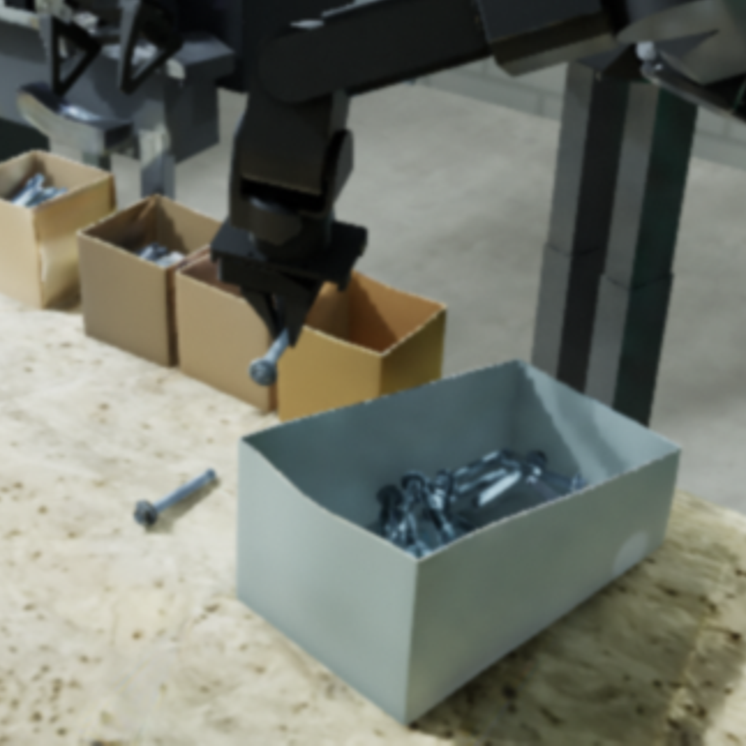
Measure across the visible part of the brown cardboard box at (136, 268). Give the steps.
Physical span ≈ 15.7 cm
Edge pixels: (113, 346), (159, 196)
Span in the image = √((159 - 113)² + (346 - 196)²) = 157 px
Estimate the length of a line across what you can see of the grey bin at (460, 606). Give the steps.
Physical span ≈ 32.2 cm
Edge pixels: (268, 621), (586, 396)
Span in the image = √((586 - 268)² + (621 - 396)²) = 390 px
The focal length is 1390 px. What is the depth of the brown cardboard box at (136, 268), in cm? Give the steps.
Depth = focal length · physical span / span in the image = 1390 · 15.7 / 157 = 139.0 cm
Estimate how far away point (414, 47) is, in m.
0.904
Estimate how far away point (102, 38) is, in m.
1.439
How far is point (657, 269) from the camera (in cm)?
158.0
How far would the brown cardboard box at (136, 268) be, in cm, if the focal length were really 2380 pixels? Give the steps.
Depth = focal length · physical span / span in the image = 2380 · 15.7 / 157 = 238.0 cm
